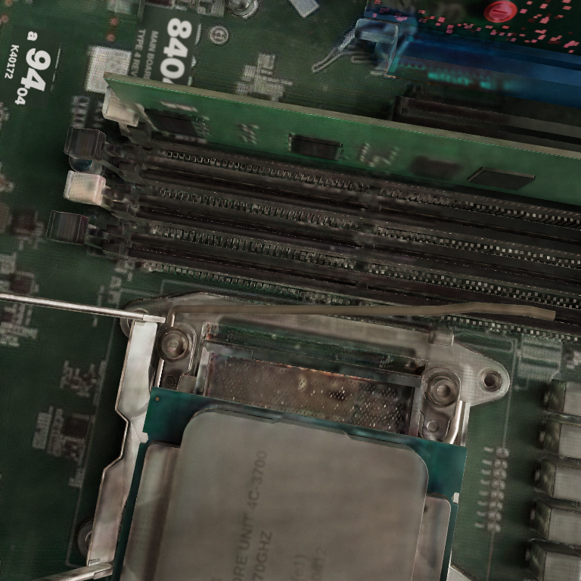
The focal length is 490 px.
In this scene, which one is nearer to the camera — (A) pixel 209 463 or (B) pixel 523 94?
(A) pixel 209 463

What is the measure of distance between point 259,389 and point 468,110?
0.091 metres

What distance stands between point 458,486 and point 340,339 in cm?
5.6

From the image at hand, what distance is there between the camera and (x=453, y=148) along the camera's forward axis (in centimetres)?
10.8

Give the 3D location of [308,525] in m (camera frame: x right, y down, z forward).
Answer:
(0.003, 0.036, 0.076)

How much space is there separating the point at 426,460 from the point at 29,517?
10.5 centimetres

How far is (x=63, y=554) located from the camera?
4.99 inches

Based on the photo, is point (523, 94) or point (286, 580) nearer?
point (286, 580)

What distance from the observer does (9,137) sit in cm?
13.5

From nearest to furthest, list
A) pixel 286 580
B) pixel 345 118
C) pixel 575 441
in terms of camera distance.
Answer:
1. pixel 286 580
2. pixel 345 118
3. pixel 575 441

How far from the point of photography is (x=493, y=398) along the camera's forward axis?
0.428 ft

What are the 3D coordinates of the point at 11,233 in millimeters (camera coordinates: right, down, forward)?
(-75, -15, 133)

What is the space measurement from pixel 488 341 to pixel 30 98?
5.57 inches

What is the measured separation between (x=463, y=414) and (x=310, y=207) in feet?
0.218

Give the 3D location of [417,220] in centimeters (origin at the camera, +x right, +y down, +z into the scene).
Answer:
(3.3, -1.8, 13.0)

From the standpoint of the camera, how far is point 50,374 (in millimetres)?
130

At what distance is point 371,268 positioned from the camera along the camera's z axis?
0.134m

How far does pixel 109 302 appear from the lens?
132 millimetres

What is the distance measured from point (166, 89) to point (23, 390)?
8.6cm

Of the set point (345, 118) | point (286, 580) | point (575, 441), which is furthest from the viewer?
point (575, 441)

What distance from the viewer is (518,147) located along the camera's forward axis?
10.3 centimetres

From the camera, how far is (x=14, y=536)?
127 mm

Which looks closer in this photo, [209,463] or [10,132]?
[209,463]
